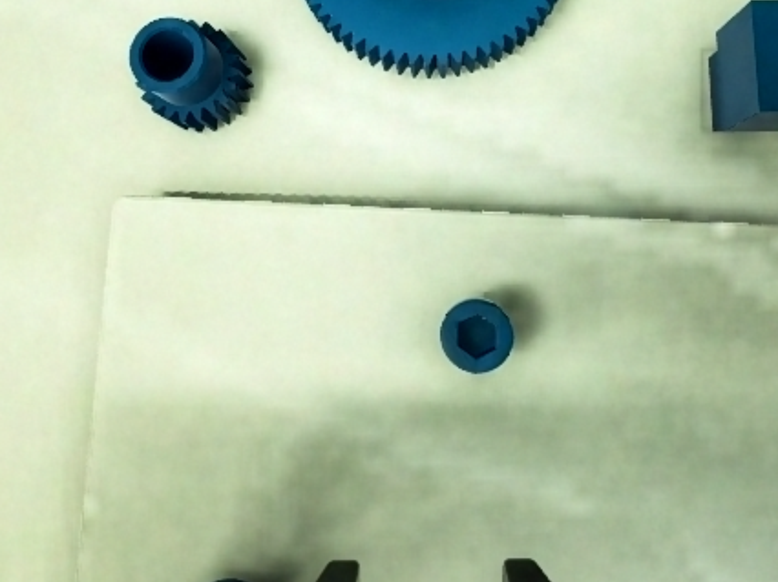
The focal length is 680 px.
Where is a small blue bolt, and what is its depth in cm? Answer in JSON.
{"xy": [479, 342], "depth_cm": 12.2}
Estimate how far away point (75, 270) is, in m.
0.152
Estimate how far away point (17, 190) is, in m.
0.154
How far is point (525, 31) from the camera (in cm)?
14.3
